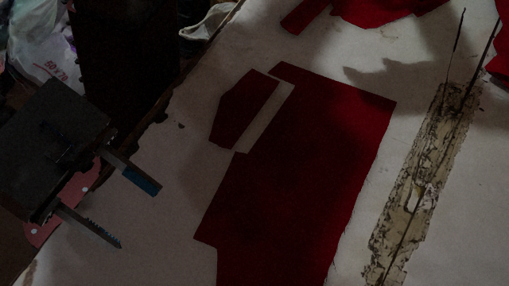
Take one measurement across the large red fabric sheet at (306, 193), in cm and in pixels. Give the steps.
Physical size ≈ 18.7 cm
Opposite edges: (229, 163), (352, 212)
Size in pixels = √((352 − 229)² + (212 − 163)²) = 132 px
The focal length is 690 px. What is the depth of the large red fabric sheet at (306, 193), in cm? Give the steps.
Distance from the camera = focal length × physical size ÷ size in pixels = 690 × 18.7 ÷ 132 = 97.8 cm
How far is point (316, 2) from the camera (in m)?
1.202
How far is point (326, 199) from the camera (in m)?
0.970
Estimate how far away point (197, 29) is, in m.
1.627
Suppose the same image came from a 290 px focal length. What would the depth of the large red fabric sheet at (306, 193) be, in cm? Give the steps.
Distance from the camera = focal length × physical size ÷ size in pixels = 290 × 18.7 ÷ 132 = 41.1 cm
